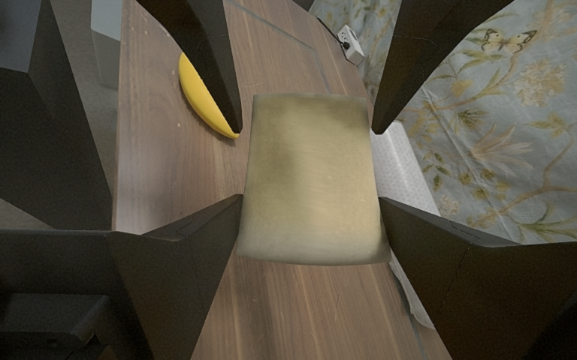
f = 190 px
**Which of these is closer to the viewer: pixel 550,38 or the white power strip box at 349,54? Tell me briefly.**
Looks like pixel 550,38.

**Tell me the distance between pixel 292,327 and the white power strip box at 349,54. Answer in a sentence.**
I'd say 86.6 cm.

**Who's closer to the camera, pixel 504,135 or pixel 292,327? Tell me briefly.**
Pixel 292,327.

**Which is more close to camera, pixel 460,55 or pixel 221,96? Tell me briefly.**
Pixel 221,96, it seems.

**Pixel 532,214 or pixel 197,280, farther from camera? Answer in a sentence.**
Pixel 532,214 sits farther back.

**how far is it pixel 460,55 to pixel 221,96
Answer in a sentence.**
I get 67.2 cm.

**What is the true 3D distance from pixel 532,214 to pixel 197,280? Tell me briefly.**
Somewhere around 71.1 cm.

